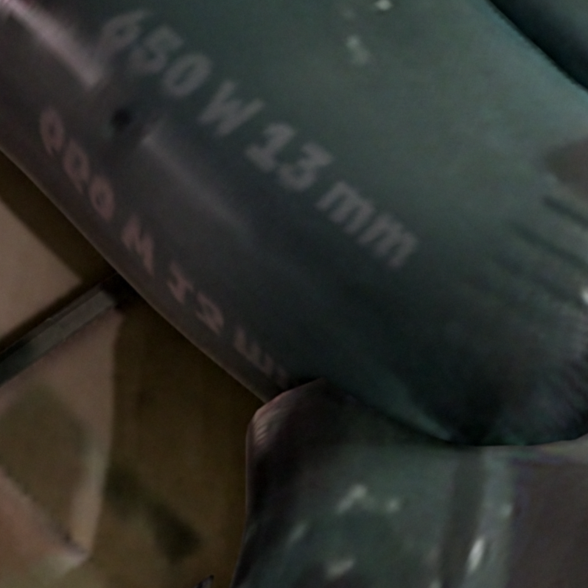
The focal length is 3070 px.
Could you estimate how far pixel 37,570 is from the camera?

654 mm

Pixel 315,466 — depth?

603 mm

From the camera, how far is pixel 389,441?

603 mm

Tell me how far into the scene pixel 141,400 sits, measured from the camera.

675 mm

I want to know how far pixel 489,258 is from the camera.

602 mm

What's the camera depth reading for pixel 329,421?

608 mm

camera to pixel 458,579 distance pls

592 mm

